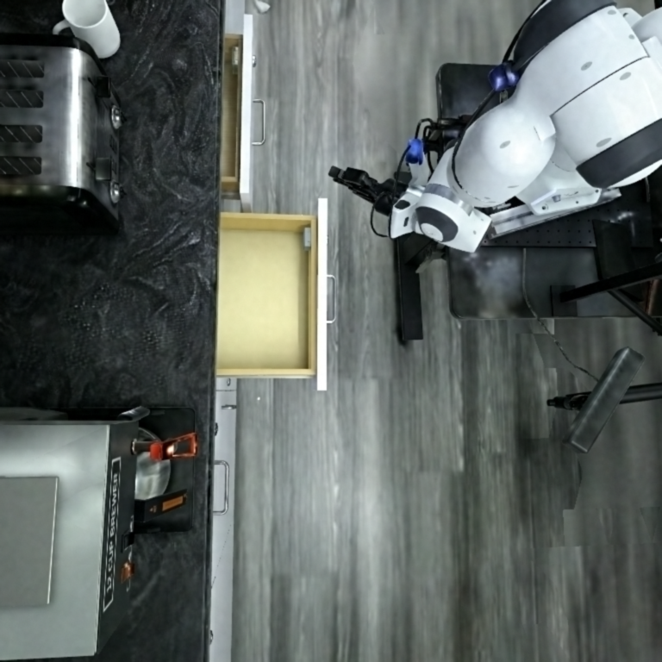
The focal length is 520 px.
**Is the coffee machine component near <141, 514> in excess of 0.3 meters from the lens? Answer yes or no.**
yes

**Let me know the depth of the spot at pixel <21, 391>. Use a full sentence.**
Looking through the camera, the spot at pixel <21, 391> is about 0.9 meters away.

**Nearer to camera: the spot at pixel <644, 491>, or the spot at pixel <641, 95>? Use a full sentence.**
Between the spot at pixel <644, 491> and the spot at pixel <641, 95>, the lens is nearest to the spot at pixel <641, 95>.

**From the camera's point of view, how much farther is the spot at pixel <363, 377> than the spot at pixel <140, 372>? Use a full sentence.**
The range offset of the spot at pixel <363, 377> beyond the spot at pixel <140, 372> is 0.9 meters.

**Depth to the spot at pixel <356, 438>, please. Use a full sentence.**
In camera coordinates, the spot at pixel <356, 438> has a depth of 1.9 meters.

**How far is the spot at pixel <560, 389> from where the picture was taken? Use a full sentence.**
In camera coordinates, the spot at pixel <560, 389> has a depth of 2.0 meters.

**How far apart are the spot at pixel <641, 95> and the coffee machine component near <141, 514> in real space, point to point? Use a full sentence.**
The spot at pixel <641, 95> and the coffee machine component near <141, 514> are 0.7 meters apart.

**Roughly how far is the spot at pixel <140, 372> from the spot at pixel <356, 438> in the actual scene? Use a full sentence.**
A string stretched from the spot at pixel <140, 372> to the spot at pixel <356, 438> would measure 1.1 meters.

